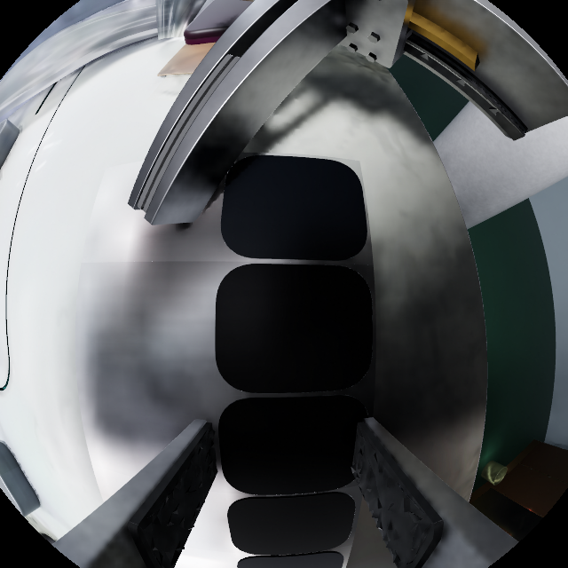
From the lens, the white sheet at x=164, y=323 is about seven centimetres away.
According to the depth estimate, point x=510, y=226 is ninety-nine centimetres from the camera.
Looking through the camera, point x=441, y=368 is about eight centimetres away.
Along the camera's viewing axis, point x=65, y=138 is eight centimetres out.
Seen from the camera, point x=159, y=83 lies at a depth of nine centimetres.
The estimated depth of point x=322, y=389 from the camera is seven centimetres.
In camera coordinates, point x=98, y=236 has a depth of eight centimetres.
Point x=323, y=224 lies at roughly eight centimetres from the camera.
